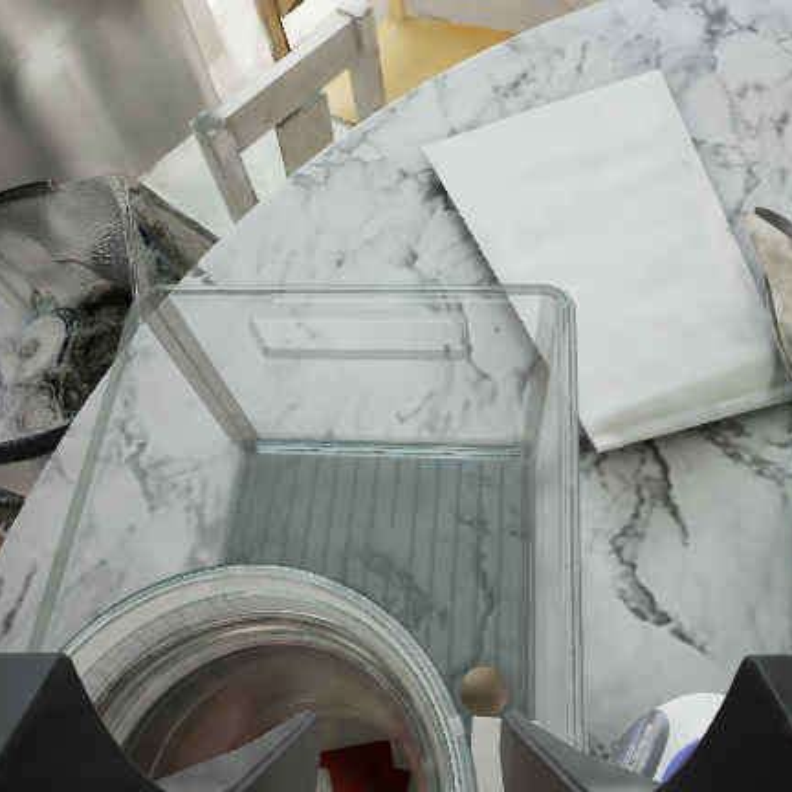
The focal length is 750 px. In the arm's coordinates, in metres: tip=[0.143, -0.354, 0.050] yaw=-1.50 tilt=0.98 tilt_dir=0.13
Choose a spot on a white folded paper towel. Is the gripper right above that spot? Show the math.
White folded paper towel: at (640, 248)
Where the gripper would land: (425, 742)
Gap right in the image: about 0.106 m
Gap up in the image: about 0.239 m
Image right, in the arm's axes = (cos(yaw), sin(yaw)) = (cos(-1.50), sin(-1.50)) = (0.071, -0.997)
Image up, in the arm's axes = (-sin(yaw), cos(yaw)) = (0.997, 0.071)
Move = gap right * image right + gap up * image up = 0.106 * (0.071, -0.997) + 0.239 * (0.997, 0.071) = (0.246, -0.089) m
Target = tip + move = (0.143, -0.354) + (0.246, -0.089) = (0.389, -0.443) m
Length of the move = sqrt(0.246^2 + (-0.089)^2) = 0.262 m
Lined up (within 0.02 m)? 0.262 >= 0.02, so no
